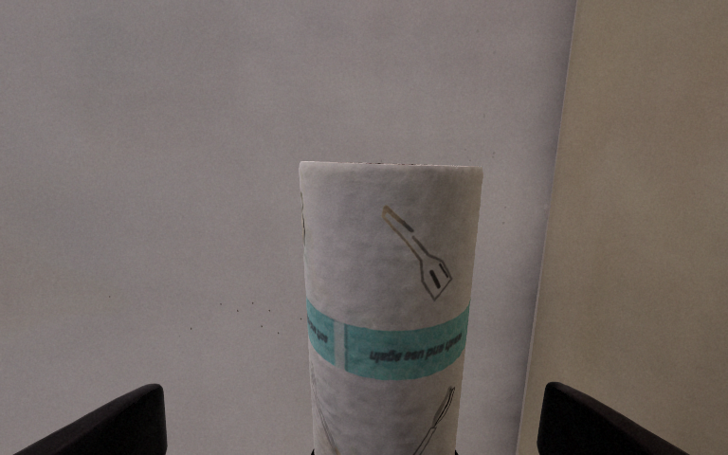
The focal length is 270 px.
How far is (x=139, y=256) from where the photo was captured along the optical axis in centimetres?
40.2

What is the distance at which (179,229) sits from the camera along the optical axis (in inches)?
15.50

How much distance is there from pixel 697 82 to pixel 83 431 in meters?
0.390

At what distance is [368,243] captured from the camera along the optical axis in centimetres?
9.3

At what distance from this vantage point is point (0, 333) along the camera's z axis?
429 millimetres

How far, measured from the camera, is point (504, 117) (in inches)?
14.20

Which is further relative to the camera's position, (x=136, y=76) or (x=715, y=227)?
(x=136, y=76)

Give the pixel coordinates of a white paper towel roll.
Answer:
(396, 390)

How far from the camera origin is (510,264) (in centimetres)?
40.4

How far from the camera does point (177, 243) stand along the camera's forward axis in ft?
1.305

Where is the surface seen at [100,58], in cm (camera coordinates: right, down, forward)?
(-33.8, -21.7, 34.6)

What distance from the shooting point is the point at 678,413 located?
0.231m

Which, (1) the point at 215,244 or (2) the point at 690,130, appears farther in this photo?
(1) the point at 215,244

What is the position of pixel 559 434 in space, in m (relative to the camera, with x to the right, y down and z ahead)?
(0.046, 0.049, 0.063)

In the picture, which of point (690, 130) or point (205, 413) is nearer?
point (690, 130)

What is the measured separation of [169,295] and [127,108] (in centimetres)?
26.9

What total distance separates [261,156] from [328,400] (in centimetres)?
33.1

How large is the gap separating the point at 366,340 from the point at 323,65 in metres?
0.355
